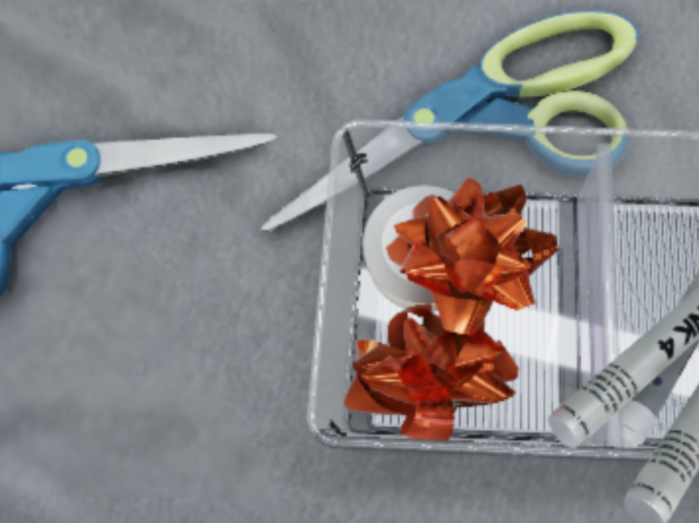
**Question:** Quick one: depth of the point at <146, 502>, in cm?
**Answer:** It's roughly 29.1 centimeters from the lens.

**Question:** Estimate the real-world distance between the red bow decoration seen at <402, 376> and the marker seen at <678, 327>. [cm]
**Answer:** Straight line: 10.3 centimeters.

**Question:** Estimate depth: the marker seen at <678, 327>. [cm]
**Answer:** Approximately 23.3 centimeters.

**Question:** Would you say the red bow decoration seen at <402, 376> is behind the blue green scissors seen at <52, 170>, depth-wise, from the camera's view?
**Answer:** no

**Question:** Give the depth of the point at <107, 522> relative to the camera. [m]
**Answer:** Maybe 0.291 meters.

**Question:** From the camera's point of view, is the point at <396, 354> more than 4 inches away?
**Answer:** yes

